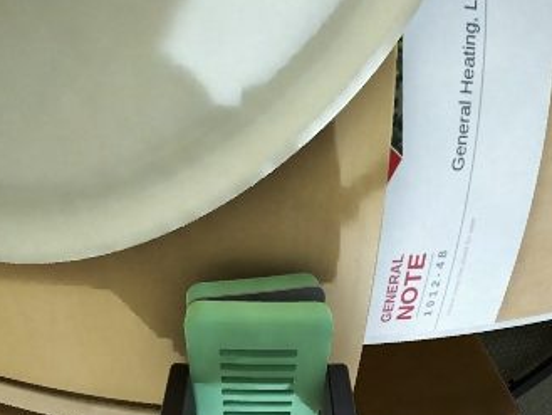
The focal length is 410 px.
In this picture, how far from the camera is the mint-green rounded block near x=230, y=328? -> 107 millimetres
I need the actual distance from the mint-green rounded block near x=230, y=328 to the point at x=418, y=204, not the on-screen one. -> 87 millimetres
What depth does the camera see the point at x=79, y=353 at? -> 146 millimetres
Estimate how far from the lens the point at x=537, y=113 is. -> 138 millimetres
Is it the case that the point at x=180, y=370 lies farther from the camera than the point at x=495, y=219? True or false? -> False
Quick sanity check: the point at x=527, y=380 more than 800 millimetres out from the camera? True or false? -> True
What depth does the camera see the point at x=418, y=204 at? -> 152 millimetres
